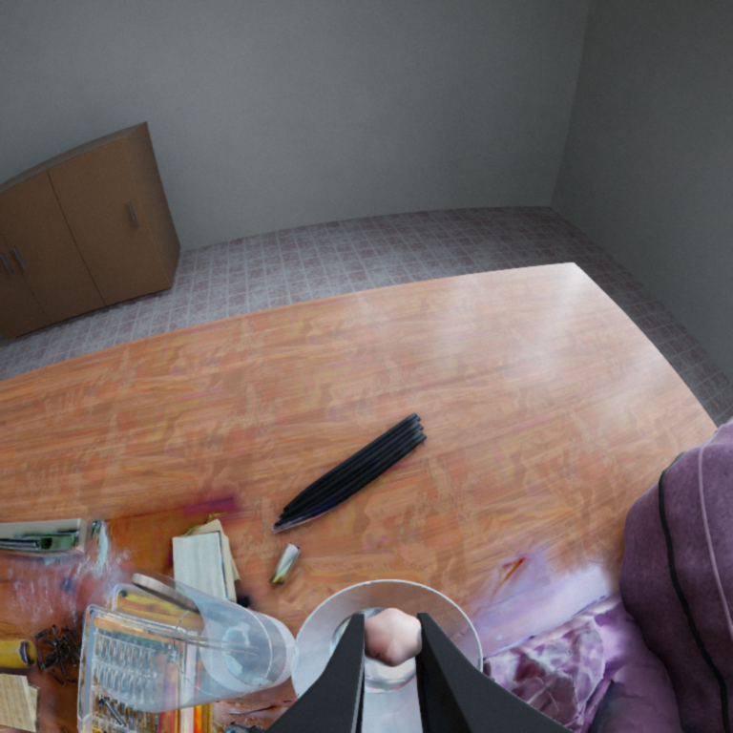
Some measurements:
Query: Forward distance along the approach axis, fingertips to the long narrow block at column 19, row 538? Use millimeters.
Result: 112 mm from the fingertips.
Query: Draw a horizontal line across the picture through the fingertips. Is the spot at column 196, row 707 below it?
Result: Yes.
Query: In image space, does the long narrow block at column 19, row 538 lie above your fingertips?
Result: Yes.
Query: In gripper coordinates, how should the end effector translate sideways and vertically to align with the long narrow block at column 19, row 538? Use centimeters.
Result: To center the long narrow block at column 19, row 538 on the tool axis, the gripper moves 34.1 cm left and 10.8 cm down.
